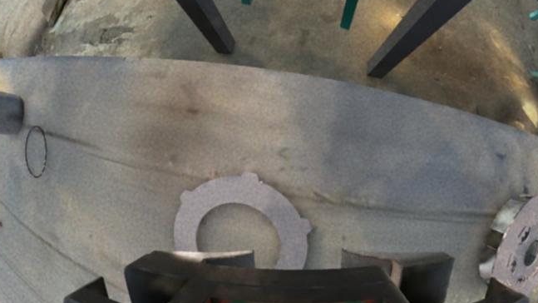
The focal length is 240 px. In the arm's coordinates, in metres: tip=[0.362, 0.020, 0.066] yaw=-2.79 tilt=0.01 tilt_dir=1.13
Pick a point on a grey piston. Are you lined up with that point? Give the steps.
Grey piston: at (20, 111)
Going straight down, the gripper lands at: (297, 241)
Offset right in the image ≈ -0.340 m
Offset up in the image ≈ 0.107 m
Image right, in the arm's axes = (cos(yaw), sin(yaw)) = (cos(-2.79), sin(-2.79)) = (-0.939, -0.344)
Image up, in the arm's axes = (-sin(yaw), cos(yaw)) = (0.344, -0.939)
Move = offset right × image right + offset up × image up = -0.340 × (-0.939, -0.344) + 0.107 × (0.344, -0.939) = (0.356, 0.016) m
New position = tip + move = (0.362, 0.020) + (0.356, 0.016) = (0.718, 0.036) m
Distance to move = √(0.356² + 0.016²) = 0.356 m
Lined up (within 0.02 m)? 0.356 ≥ 0.02, so no
